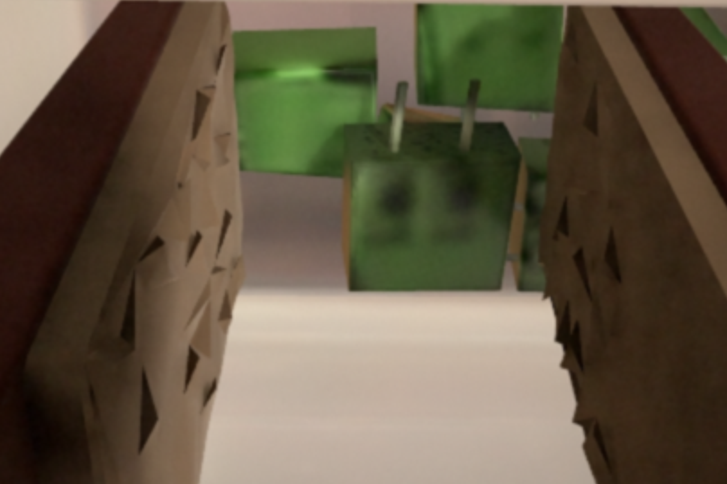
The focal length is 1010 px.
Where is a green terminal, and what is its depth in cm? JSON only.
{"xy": [448, 206], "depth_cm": 7.6}
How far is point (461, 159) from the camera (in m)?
0.075
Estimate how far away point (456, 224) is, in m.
0.077
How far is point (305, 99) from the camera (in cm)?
8.0
